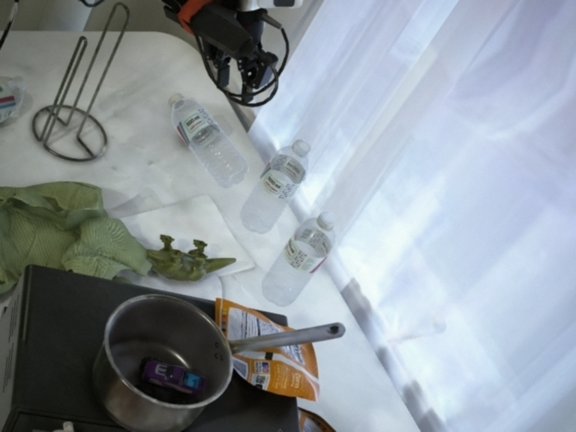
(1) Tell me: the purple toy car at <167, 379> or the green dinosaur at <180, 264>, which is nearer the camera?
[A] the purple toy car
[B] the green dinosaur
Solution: [A]
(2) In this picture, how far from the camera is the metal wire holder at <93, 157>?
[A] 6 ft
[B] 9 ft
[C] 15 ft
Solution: [A]
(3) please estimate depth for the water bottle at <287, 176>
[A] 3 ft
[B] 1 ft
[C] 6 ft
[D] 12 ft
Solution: [C]
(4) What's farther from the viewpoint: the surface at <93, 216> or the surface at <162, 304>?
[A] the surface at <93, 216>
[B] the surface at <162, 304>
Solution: [A]
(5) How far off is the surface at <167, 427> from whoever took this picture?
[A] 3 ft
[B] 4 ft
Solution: [B]
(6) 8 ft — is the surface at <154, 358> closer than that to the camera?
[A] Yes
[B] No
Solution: [A]
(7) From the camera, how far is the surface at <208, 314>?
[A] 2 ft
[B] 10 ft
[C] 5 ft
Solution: [C]
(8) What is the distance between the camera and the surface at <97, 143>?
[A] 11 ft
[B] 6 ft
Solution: [B]
